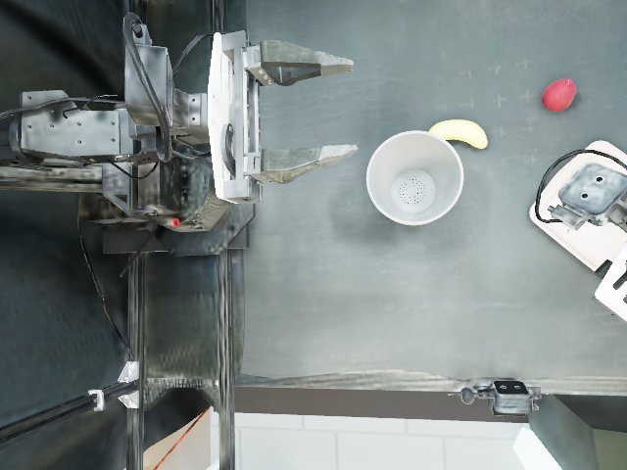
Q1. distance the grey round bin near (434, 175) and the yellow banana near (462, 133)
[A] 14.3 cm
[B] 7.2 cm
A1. [B] 7.2 cm

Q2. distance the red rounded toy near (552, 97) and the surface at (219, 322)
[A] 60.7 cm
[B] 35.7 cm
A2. [A] 60.7 cm

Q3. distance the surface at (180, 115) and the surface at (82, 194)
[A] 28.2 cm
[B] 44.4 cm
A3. [B] 44.4 cm

